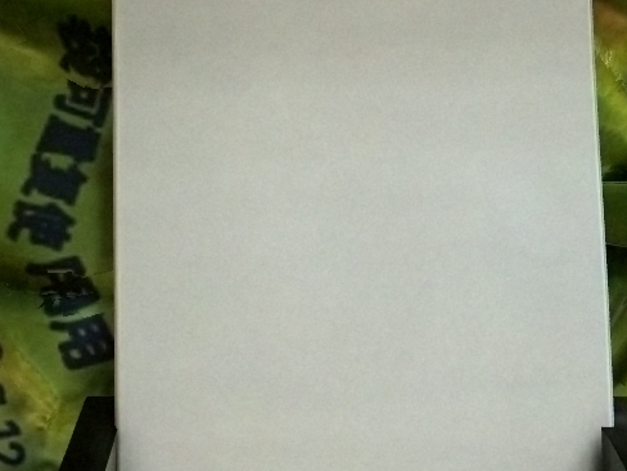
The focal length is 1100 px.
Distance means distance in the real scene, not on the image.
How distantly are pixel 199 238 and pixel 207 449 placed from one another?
3.3cm

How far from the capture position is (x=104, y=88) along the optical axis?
0.229 m

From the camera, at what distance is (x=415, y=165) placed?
0.569 feet

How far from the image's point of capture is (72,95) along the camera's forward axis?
0.751 feet

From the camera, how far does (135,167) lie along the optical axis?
0.172 meters

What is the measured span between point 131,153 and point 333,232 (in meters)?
0.034

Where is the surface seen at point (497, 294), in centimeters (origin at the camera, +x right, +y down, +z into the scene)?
(2.9, 0.9, 17.2)

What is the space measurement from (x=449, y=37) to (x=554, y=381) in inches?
2.21

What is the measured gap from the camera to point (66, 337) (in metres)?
0.227

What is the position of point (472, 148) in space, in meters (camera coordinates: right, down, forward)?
(0.025, -0.014, 0.174)

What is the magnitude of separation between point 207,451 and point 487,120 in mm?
68

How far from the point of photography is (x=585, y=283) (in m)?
0.173

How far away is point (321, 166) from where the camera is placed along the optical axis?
173mm

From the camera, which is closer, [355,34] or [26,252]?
[355,34]

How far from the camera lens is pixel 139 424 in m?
0.169

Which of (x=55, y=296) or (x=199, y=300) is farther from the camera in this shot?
(x=55, y=296)

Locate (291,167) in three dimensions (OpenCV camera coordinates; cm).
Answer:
(-0.4, -1.1, 17.3)

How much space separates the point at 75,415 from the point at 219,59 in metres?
0.097

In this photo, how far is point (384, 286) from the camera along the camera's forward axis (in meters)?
0.172

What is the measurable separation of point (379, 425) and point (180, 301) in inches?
1.43

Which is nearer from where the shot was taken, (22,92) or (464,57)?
(464,57)
